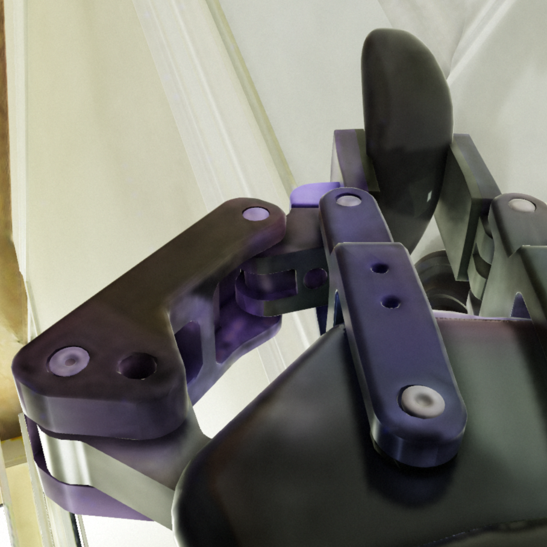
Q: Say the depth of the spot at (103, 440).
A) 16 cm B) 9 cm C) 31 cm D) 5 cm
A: B)
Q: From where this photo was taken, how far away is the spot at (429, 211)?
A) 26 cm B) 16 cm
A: B)
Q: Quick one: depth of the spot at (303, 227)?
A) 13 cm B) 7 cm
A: A)
